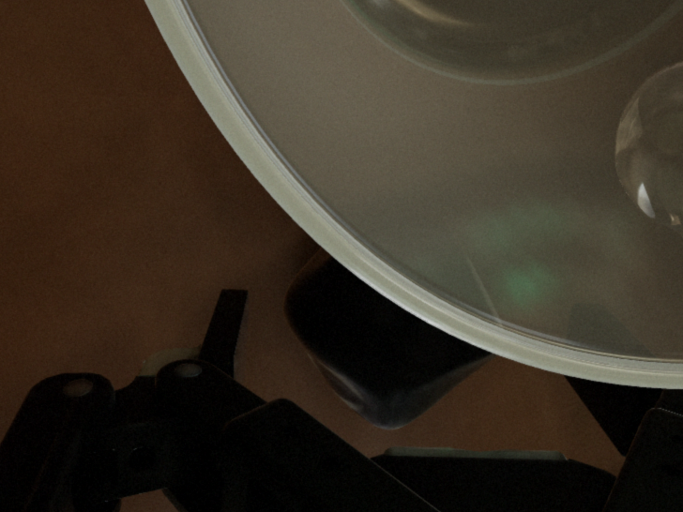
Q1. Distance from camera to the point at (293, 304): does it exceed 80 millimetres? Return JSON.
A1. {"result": true}

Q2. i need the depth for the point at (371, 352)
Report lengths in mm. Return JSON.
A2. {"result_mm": 146}

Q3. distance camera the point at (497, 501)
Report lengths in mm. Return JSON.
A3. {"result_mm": 90}

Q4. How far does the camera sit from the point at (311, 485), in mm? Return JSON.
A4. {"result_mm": 82}

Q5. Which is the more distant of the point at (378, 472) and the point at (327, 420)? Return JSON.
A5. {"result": "point at (327, 420)"}

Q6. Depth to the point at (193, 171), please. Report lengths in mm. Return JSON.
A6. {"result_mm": 183}

